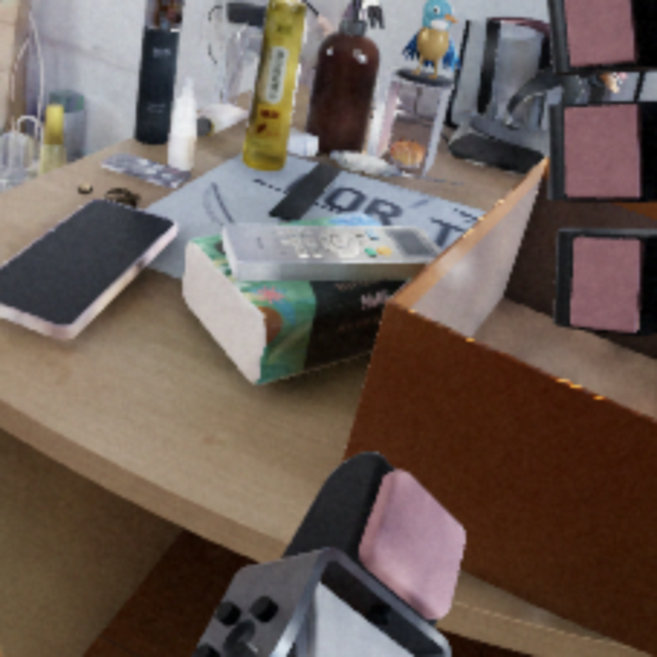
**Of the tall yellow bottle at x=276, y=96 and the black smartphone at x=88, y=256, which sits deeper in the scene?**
the tall yellow bottle

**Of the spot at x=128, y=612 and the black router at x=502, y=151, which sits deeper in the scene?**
the spot at x=128, y=612

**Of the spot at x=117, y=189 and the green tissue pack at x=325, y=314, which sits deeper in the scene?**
the spot at x=117, y=189

